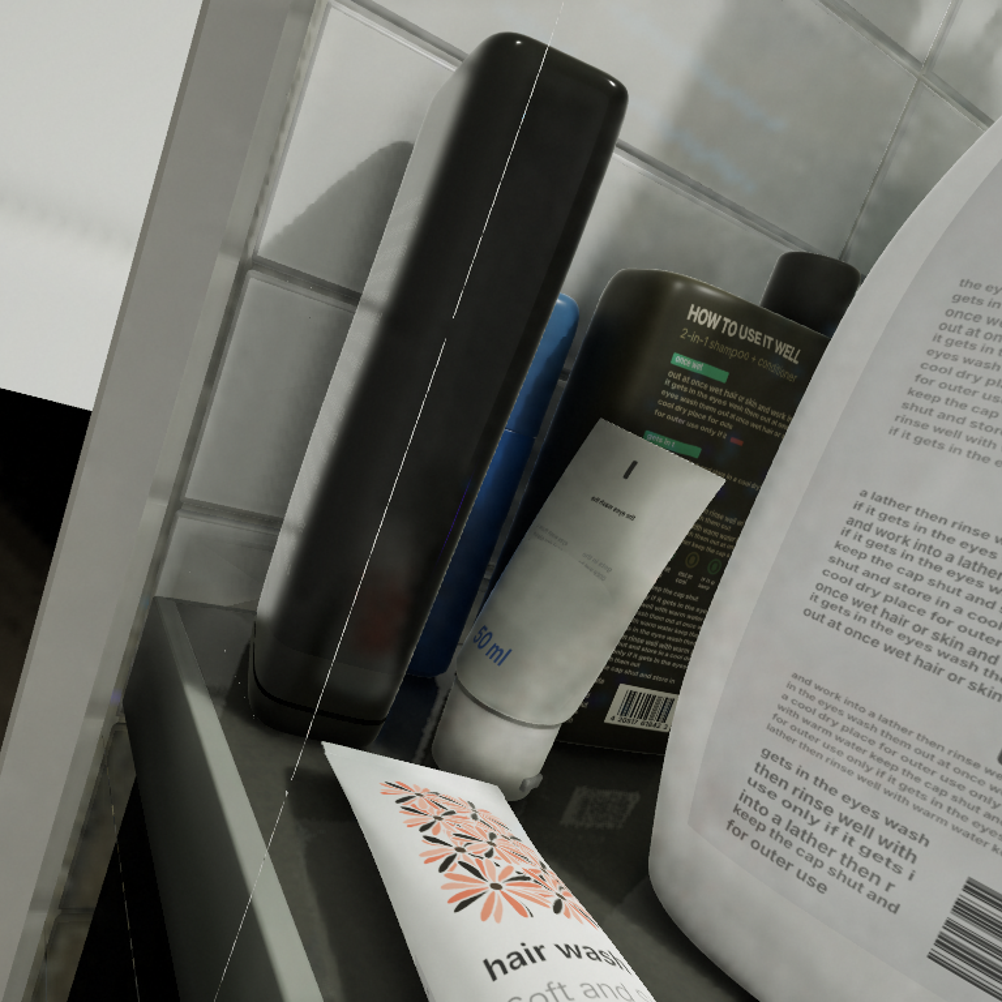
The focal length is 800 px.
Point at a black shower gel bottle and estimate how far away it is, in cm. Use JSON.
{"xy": [360, 469], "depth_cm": 17.8}
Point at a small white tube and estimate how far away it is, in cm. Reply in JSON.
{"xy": [529, 690], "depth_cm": 18.7}
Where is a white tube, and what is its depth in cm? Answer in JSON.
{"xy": [474, 843], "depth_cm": 13.9}
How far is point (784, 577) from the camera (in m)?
0.163
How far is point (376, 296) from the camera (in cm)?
19.7
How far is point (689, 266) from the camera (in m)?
0.287
